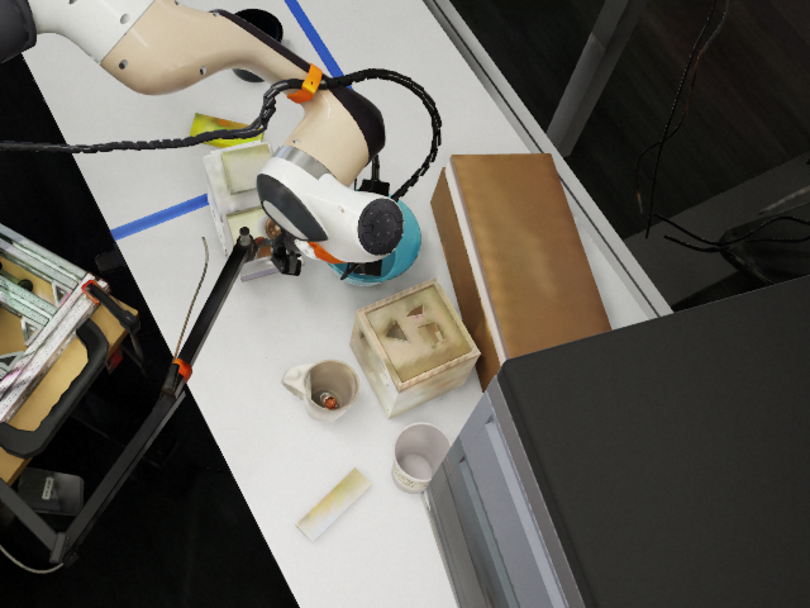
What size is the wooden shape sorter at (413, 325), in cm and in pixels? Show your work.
Physical size ~ 12.0 cm
Edge pixels: (401, 300), (435, 367)
Size in the image = sqrt((435 - 401)**2 + (367 - 300)**2) = 75 px
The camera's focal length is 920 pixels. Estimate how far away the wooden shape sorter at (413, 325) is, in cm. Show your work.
Depth = focal length * physical size / size in the image = 920 * 12.0 / 75 = 147.2 cm
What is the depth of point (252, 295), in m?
1.55
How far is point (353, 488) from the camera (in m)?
1.42
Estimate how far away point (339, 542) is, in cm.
139.1
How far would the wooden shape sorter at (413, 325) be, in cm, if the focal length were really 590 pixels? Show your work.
Depth = focal length * physical size / size in the image = 590 * 12.0 / 75 = 94.4 cm
